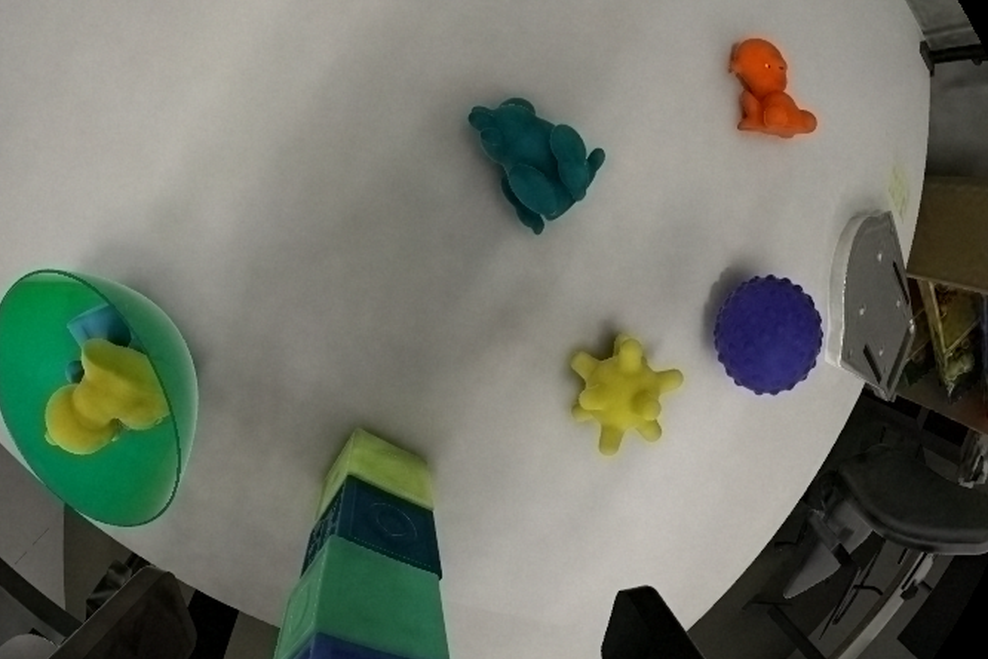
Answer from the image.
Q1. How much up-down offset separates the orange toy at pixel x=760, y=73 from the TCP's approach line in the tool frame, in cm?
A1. up: 22.9 cm

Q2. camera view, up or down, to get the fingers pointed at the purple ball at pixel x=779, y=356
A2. up

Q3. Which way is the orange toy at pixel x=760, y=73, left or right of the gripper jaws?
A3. right

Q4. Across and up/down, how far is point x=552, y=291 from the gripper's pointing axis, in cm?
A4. right: 8.0 cm, up: 6.1 cm

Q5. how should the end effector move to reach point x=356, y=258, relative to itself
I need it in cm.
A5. left: 3.9 cm, up: 8.0 cm, forward: 17.3 cm

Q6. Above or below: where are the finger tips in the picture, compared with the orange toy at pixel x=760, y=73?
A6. below

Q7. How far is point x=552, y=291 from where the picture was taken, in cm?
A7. 25.4 cm

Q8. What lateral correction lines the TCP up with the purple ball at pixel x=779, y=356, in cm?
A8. right: 22.2 cm

